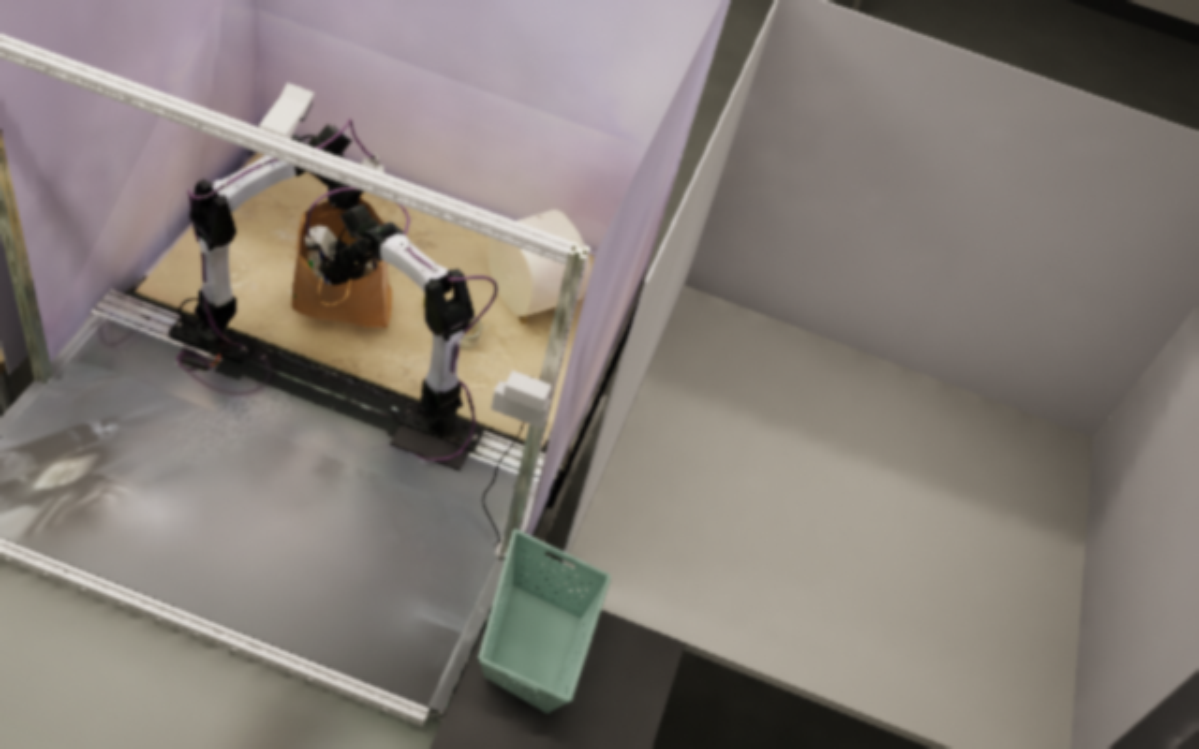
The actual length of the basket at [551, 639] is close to 0.31m.
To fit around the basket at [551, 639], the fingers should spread 0.21m.
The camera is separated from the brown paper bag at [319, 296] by 2.88m.
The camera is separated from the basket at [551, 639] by 2.71m.
